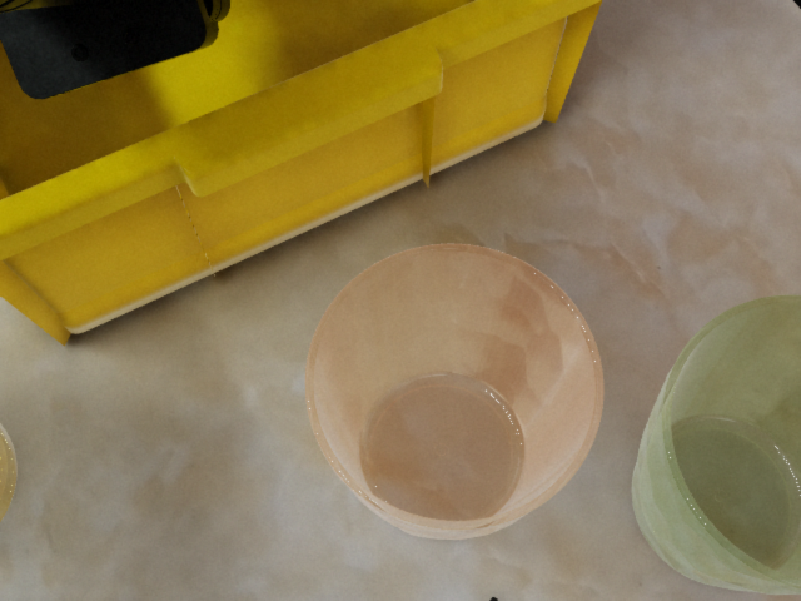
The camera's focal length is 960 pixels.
The physical width of the translucent orange cup at (456, 353) comes out to 8 cm.
In camera coordinates, the translucent orange cup at (456, 353) has a depth of 35 cm.
